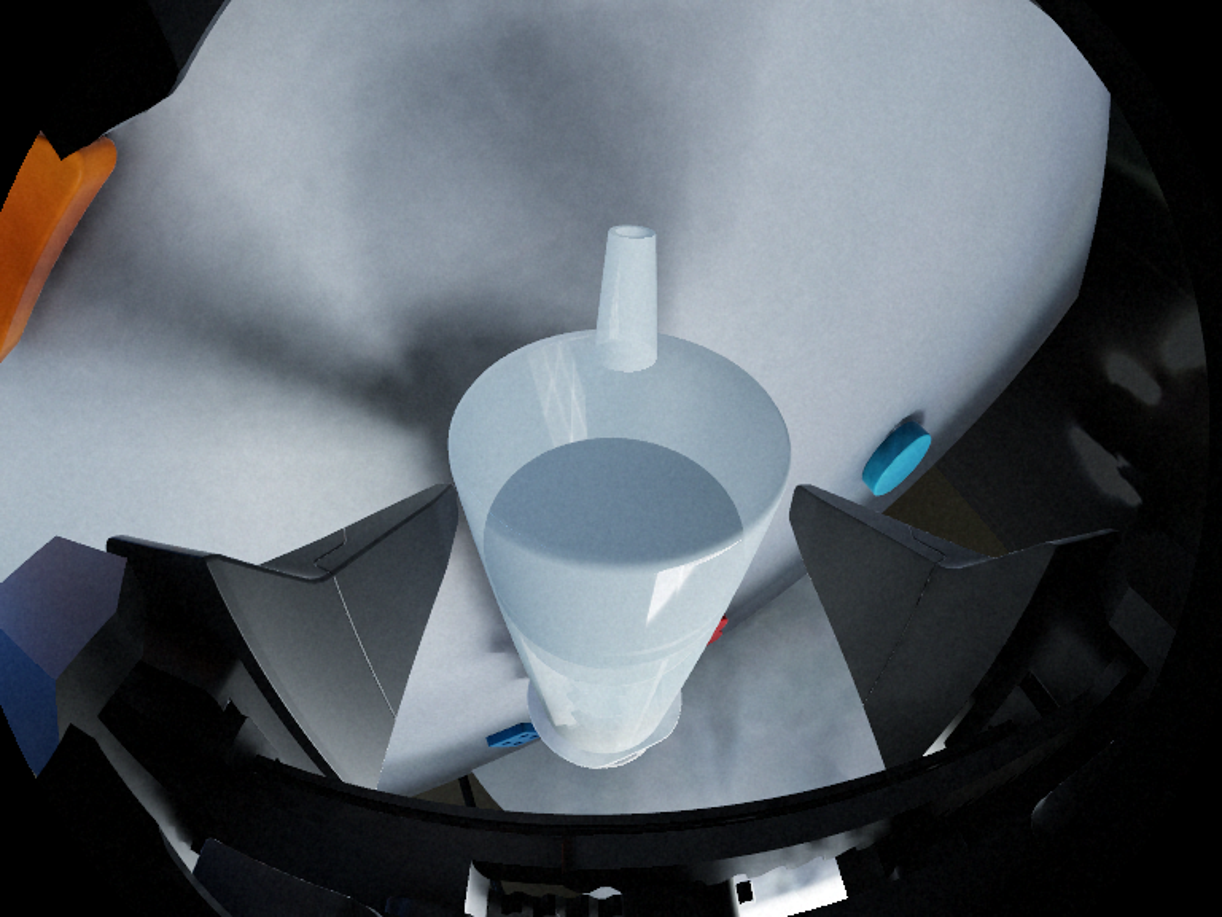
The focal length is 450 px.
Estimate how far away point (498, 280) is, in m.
0.09
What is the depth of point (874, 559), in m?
0.08
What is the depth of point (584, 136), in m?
0.08
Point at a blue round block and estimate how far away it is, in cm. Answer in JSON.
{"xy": [902, 454], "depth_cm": 23.4}
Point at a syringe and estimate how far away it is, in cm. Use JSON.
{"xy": [584, 551], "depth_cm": 6.4}
